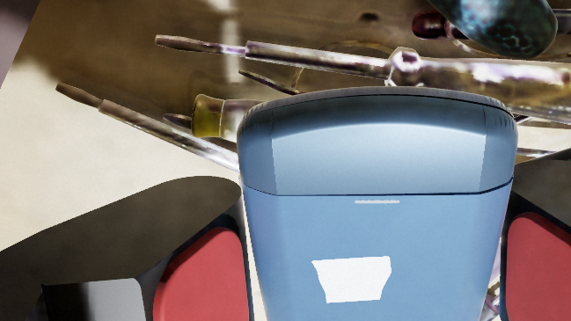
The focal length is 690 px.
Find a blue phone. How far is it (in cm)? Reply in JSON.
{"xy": [347, 144], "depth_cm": 13.4}
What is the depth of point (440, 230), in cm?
15.0
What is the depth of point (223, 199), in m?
0.16
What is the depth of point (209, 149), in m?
0.22
